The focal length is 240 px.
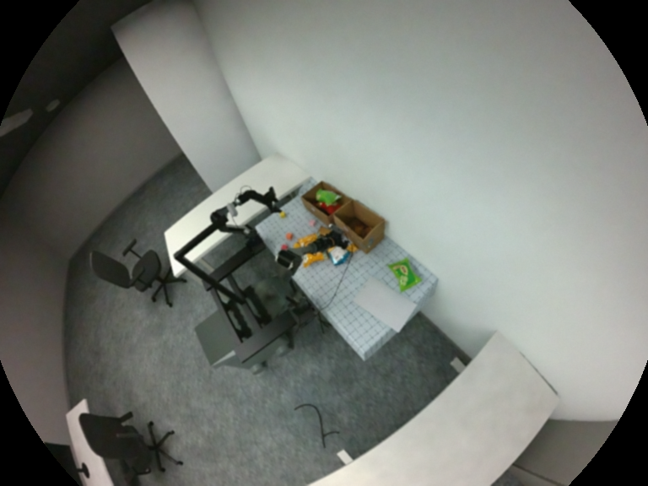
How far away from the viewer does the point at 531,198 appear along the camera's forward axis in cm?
52.2

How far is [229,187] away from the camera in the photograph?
2.074 metres

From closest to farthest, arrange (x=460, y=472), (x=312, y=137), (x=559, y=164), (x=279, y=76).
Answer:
1. (x=559, y=164)
2. (x=460, y=472)
3. (x=279, y=76)
4. (x=312, y=137)

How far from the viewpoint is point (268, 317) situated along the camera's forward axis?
1503 millimetres

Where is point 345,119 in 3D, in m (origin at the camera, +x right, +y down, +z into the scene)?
(0.106, -0.607, 1.056)

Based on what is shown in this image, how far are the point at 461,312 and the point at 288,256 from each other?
1.142 metres

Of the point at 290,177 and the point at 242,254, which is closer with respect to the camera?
the point at 242,254

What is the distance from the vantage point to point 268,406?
1.713 metres

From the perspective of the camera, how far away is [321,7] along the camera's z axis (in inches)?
23.48

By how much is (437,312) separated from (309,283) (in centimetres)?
100.0

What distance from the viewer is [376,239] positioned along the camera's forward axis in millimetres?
1473

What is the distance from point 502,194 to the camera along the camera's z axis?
2.023ft

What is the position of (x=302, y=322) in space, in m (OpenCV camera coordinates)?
(-0.117, 0.433, 1.236)

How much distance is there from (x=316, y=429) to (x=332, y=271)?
137.1 cm

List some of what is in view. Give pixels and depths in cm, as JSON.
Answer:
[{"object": "brown cardboard box", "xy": [355, 213], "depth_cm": 163.1}, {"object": "flat white rectangle", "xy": [390, 304], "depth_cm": 128.9}, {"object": "green snack bag", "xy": [408, 276], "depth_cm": 128.5}]

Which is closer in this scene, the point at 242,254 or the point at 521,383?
the point at 521,383

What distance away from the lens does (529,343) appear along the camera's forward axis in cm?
83.3

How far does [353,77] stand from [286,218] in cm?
118.7
